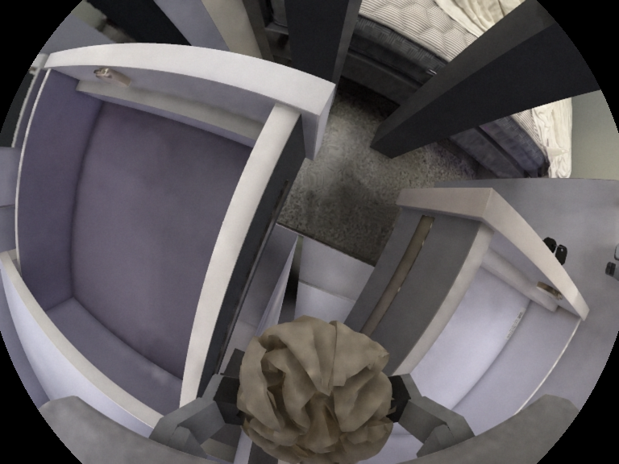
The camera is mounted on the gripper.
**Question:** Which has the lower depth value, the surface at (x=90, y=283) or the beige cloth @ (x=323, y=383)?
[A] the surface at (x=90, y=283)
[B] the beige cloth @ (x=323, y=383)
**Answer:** B

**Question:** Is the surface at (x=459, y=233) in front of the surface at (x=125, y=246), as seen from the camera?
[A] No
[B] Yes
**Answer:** B

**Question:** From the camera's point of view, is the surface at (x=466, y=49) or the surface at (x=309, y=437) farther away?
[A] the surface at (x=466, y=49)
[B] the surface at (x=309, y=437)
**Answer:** A

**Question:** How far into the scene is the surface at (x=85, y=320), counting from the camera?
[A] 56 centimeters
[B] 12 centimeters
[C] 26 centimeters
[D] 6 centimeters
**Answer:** C

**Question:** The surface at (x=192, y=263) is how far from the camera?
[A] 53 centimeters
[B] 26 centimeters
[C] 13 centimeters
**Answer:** B

